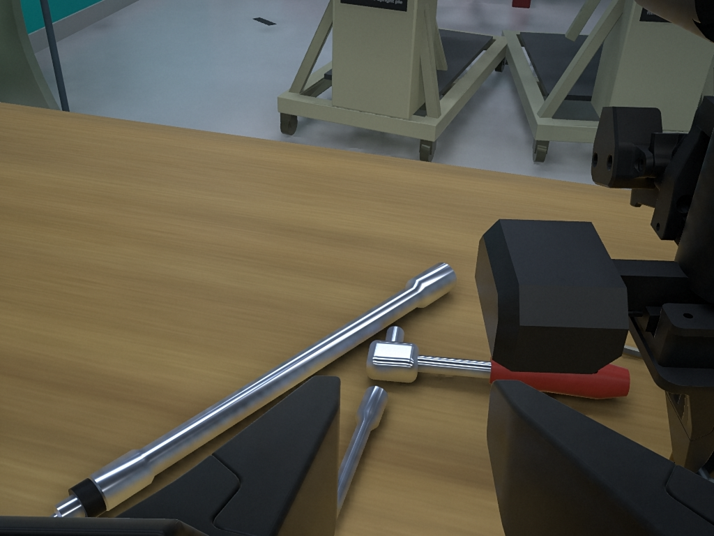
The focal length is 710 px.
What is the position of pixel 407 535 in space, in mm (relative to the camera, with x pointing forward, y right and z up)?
(332, 24, -125)

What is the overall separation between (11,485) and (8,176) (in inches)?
14.17

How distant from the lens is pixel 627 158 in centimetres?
26.9

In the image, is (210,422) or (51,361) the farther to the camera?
(51,361)

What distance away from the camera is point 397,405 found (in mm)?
404

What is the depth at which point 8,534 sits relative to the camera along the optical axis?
1.31 inches

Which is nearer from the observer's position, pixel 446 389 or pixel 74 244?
pixel 446 389

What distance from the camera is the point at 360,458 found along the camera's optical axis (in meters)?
0.370

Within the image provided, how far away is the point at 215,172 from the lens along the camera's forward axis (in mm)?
644

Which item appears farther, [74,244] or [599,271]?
[74,244]

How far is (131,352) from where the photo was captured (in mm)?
434

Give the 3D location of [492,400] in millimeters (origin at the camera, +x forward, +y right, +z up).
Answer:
(106, 20, -20)

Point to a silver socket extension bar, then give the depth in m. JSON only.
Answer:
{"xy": [374, 396], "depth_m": 0.389}

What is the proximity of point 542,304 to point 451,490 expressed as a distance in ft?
0.555

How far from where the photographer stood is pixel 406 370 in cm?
40.9

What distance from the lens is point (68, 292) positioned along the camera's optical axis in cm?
48.4

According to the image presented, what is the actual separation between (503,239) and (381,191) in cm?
38.3

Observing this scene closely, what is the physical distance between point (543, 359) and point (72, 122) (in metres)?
0.643
